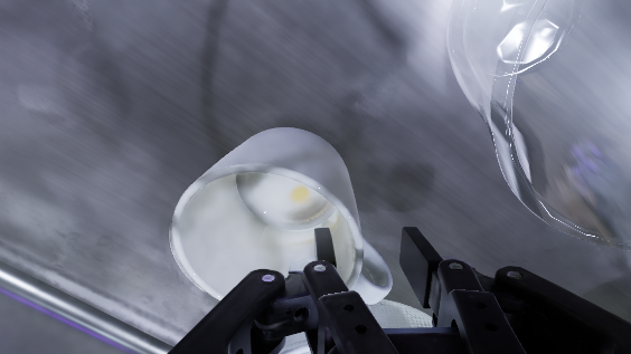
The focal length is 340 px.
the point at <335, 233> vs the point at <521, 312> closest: The point at <521, 312>.
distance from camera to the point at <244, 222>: 21.3 cm.
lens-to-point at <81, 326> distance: 25.8 cm.
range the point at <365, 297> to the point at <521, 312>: 7.3 cm.
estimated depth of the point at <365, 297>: 17.0 cm.
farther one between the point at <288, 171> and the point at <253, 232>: The point at <253, 232>.
